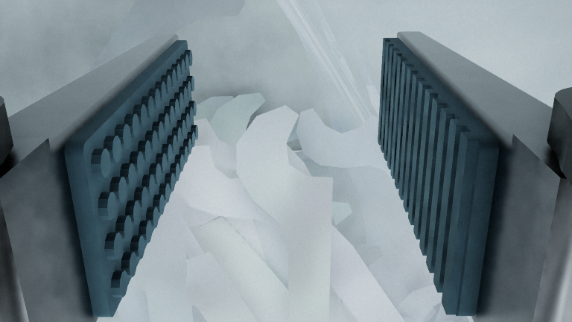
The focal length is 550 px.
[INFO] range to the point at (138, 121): 3 inches.
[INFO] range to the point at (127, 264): 3 inches.
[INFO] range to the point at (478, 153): 2 inches.
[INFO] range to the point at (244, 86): 8 inches.
